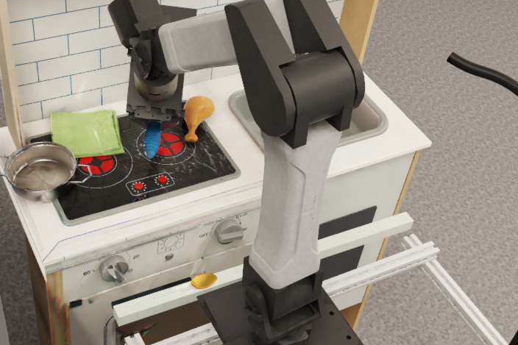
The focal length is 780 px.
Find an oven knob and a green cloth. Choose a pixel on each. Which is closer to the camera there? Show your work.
Oven knob: pixel (111, 269), depth: about 108.8 cm
Green cloth: pixel (97, 128), depth: about 120.7 cm
Depths: 108.8 < 120.7
Closer to the camera: oven knob
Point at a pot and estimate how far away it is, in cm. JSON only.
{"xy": [40, 166], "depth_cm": 114.6}
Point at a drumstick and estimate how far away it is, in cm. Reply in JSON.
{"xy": [203, 107], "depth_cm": 123.3}
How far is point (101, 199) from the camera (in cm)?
111.2
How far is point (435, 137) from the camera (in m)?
2.305
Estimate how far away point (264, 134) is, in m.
0.736
